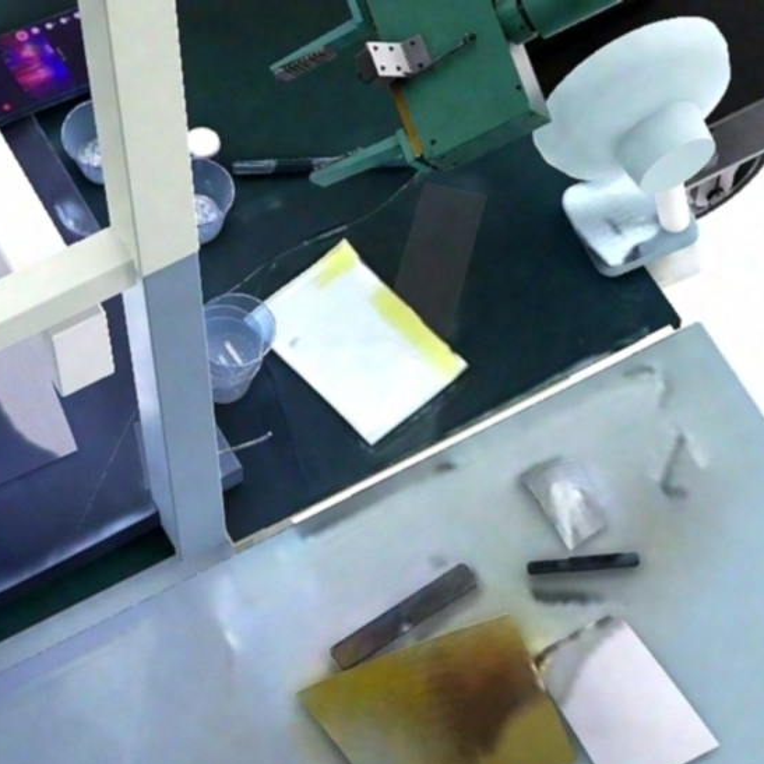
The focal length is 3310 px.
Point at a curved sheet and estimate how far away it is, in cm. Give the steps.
Position in the image: (578, 499)
Opposite edges: (546, 465), (592, 534)
Apparent span = √((592 - 546)² + (534 - 465)²) = 83 px
Physical span ≈ 6.7 cm
Depth = focal length × physical span / apparent span = 3310 × 6.7 / 83 = 267.2 cm
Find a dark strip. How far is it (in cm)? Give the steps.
Position in the image: (349, 651)
Opposite edges: (335, 661), (471, 572)
Apparent span = √((471 - 335)² + (661 - 572)²) = 163 px
Physical span ≈ 12.6 cm
Depth = focal length × physical span / apparent span = 3310 × 12.6 / 163 = 255.9 cm
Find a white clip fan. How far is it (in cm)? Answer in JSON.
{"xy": [625, 102], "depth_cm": 248.0}
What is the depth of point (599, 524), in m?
2.546
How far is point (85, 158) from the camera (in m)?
2.672
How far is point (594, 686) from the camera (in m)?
2.482
